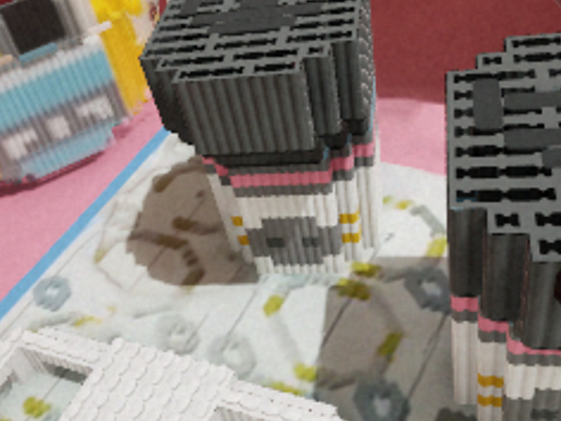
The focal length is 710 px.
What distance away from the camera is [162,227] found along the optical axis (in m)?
0.304

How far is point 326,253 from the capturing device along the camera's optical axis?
0.259 metres

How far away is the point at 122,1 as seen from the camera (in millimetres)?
342

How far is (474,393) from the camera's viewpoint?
0.212 metres

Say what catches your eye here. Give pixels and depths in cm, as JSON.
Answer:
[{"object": "large yellow blue model", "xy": [74, 86], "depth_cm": 33.5}]

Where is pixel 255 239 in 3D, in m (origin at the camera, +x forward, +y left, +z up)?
(0.259, 0.009, -0.011)

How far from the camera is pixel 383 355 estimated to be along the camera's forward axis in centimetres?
23.6

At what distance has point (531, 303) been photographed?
5.16 inches

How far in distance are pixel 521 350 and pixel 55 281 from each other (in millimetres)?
192

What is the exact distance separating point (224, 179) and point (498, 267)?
132mm

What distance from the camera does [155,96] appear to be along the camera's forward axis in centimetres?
21.2

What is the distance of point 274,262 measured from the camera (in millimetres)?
267

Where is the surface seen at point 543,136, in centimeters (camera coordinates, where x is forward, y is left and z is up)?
(14.8, -5.4, 1.5)
